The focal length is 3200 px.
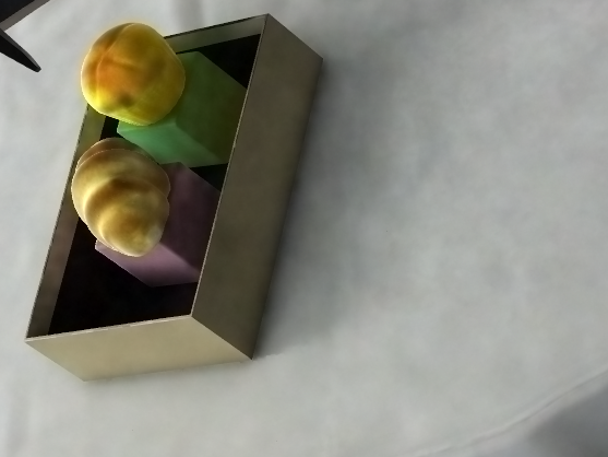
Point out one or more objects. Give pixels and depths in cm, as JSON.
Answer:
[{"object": "croissant", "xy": [123, 186], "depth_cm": 216.5}]

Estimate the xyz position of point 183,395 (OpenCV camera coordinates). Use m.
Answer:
(-0.082, 0.114, 2.192)

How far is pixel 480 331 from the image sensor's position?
204.5cm

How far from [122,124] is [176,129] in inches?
1.94

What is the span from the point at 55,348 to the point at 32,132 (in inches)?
10.69

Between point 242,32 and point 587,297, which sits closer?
point 587,297

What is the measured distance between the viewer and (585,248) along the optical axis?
2.02 m

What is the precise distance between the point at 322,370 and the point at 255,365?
0.202 feet

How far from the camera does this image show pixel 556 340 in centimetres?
200.0

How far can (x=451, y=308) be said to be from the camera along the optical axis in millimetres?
2070

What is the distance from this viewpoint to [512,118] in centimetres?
211.9

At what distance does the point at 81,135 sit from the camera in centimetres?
229.0

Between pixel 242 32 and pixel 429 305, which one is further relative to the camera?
pixel 242 32

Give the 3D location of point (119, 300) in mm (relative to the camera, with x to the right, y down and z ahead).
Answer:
(-131, 51, 2278)

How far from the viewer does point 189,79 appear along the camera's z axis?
7.376 ft

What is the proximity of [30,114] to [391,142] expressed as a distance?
384 mm

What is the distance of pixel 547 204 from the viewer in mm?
2061
